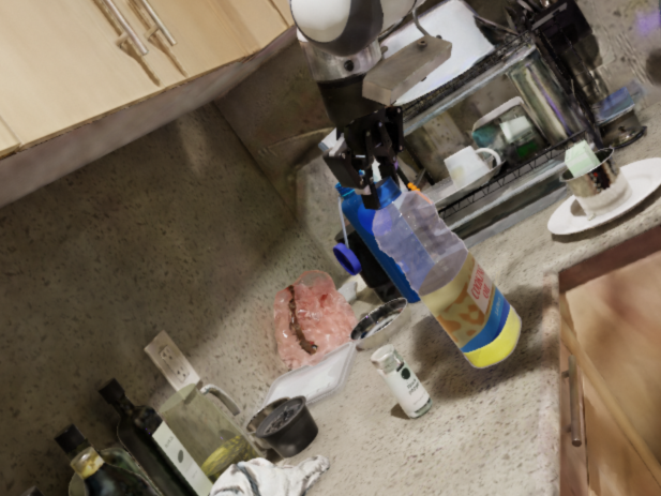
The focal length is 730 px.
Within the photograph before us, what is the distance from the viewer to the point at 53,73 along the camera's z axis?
3.042 ft

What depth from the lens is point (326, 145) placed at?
153.9 centimetres

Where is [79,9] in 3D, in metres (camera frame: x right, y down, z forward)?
(-0.360, -0.343, 1.050)

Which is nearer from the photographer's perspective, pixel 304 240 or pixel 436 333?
pixel 436 333

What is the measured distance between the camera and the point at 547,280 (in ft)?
3.818

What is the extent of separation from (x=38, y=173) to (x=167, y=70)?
261 millimetres

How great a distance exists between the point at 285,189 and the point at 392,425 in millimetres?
1008

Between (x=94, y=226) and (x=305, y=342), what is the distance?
0.456 m

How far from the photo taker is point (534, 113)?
58.79 inches

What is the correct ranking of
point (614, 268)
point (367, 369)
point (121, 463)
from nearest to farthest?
1. point (121, 463)
2. point (614, 268)
3. point (367, 369)

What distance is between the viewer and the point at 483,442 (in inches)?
34.13

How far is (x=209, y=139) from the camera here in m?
1.793

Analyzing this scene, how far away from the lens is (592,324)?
4.102 ft

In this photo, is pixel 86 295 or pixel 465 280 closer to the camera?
pixel 465 280

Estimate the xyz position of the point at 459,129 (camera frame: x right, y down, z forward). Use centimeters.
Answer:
(31.0, -28.7, 176.7)

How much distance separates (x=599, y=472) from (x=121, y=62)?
35.13 inches

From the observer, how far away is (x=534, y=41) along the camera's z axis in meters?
1.479

